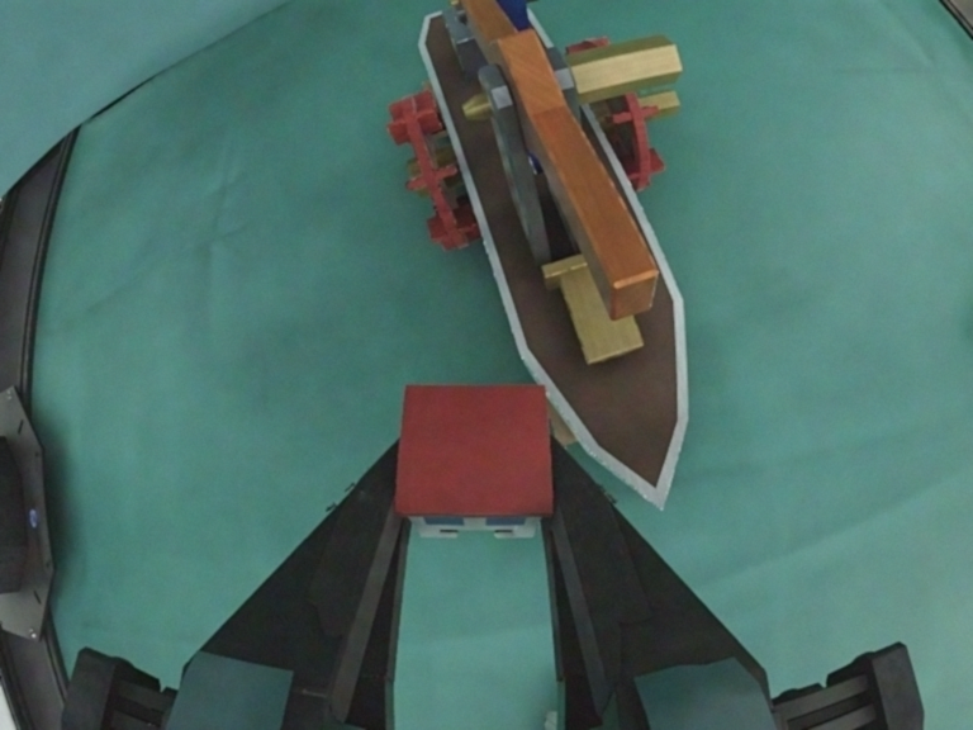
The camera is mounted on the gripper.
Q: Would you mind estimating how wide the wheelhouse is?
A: Close to 1.3 inches.
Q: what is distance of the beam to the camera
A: Around 2.9 inches.
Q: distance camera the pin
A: I'd say 3.4 inches.
